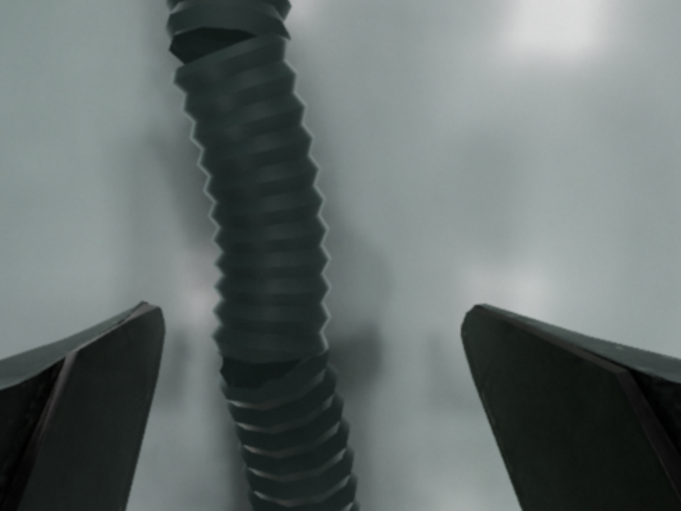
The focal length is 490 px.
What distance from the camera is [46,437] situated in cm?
6.7

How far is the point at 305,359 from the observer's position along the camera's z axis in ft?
0.47

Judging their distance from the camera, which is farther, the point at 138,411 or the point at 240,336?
the point at 240,336

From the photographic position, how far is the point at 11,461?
0.06 meters

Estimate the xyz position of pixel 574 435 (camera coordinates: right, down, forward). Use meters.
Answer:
(0.039, 0.031, 0.095)

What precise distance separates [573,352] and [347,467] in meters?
0.09

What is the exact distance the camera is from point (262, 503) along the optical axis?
0.500 ft

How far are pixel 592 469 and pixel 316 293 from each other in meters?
0.07

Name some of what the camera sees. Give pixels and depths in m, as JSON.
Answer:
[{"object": "dark vacuum hose", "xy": [283, 216], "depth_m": 0.134}]

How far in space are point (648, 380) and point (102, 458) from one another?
0.300 feet

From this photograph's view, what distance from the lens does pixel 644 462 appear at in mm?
78

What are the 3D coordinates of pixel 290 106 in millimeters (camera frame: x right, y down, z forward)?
(-15, -41, 132)

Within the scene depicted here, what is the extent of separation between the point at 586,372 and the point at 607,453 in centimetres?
1.2

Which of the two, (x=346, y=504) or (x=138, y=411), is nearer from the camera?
(x=138, y=411)

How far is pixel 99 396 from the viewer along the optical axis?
0.09 m

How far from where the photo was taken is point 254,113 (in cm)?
12.6

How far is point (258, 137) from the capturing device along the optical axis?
12.9 centimetres

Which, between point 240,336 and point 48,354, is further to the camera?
point 240,336
